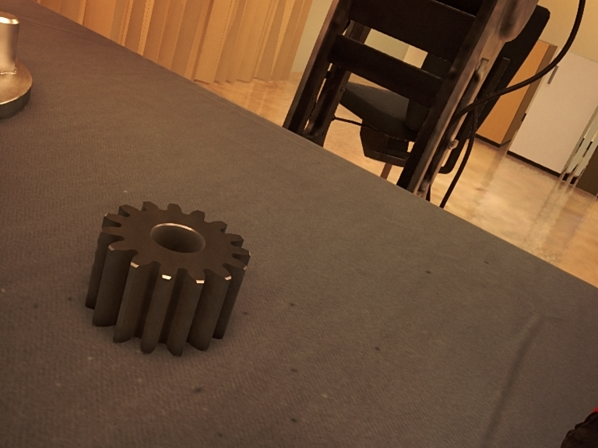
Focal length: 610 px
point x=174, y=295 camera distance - 16 cm
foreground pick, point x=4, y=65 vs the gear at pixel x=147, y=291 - The gear at pixel x=147, y=291
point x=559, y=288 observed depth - 30 cm
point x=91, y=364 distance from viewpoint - 15 cm
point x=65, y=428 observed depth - 14 cm
